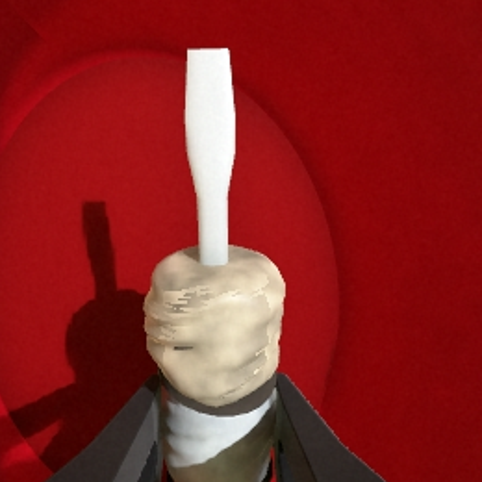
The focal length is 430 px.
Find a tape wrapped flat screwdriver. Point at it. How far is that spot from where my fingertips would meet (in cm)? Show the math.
Where the fingertips would meet: at (218, 393), depth ≈ 10.7 cm
Tape wrapped flat screwdriver: at (191, 332), depth ≈ 7.5 cm
Ahead = object depth - fingertip depth = 7.5 - 10.7 = -3.2 cm
Right of the fingertips ≈ -0.4 cm
Down from the fingertips ≈ -2.2 cm
Straight-line distance = sqrt(ahead^2 + right^2 + down^2) = sqrt((-3.2)^2 + (-0.4)^2 + (-2.2)^2) = 3.9 cm
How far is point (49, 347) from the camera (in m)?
0.151
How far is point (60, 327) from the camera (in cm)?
14.9
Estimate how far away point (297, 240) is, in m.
0.146
